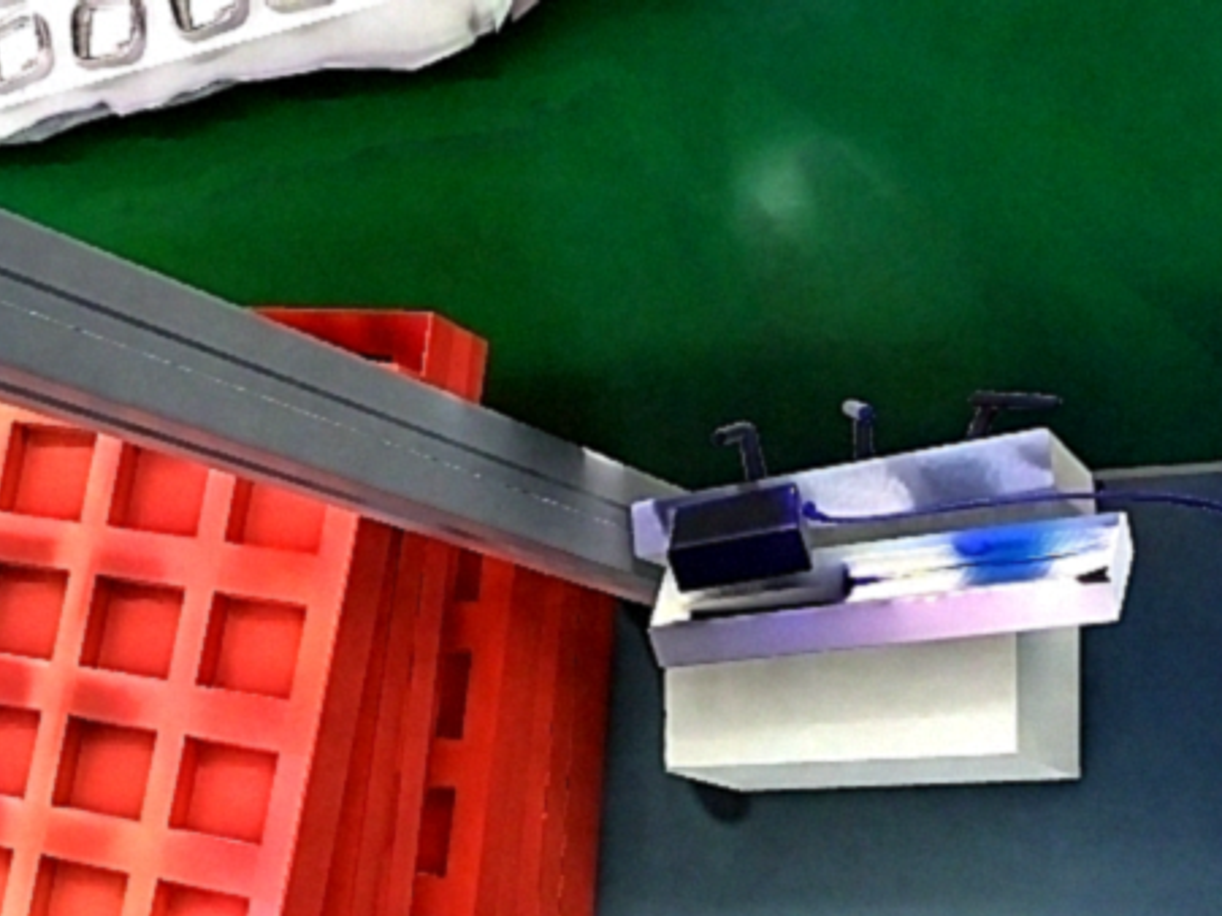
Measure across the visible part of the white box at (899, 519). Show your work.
Actual span ≈ 25.6 cm
Edges: (634, 547), (1158, 493)
Apparent span = √((1158 − 634)² + (547 − 493)²) = 527 px
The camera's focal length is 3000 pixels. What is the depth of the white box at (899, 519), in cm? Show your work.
Depth = focal length × actual span ÷ apparent span = 3000 × 25.6 ÷ 527 = 145.7 cm
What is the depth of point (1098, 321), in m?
1.533
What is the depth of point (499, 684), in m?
1.512
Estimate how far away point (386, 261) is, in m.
1.742
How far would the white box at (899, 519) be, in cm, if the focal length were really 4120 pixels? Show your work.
Depth = focal length × actual span ÷ apparent span = 4120 × 25.6 ÷ 527 = 200.1 cm
